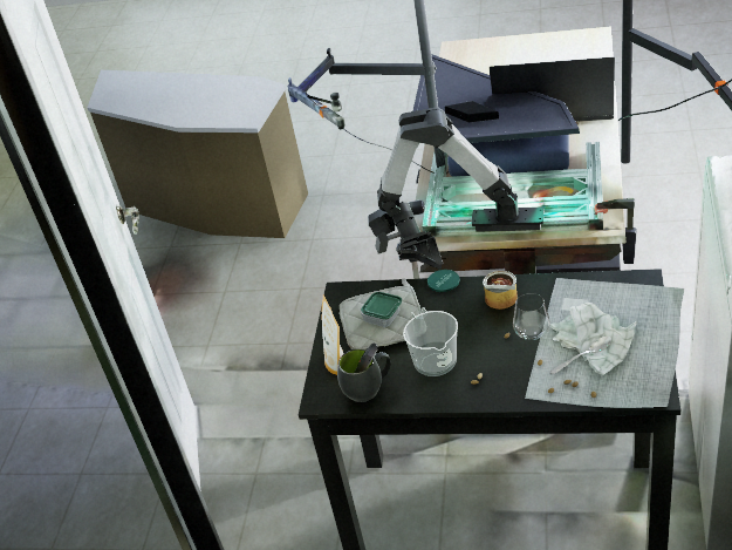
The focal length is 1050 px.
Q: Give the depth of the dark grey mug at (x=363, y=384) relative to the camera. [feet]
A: ~8.3 feet.
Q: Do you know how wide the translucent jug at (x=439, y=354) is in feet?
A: ~0.4 feet.
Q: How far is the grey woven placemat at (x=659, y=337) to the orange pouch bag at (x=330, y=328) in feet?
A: ~2.7 feet.
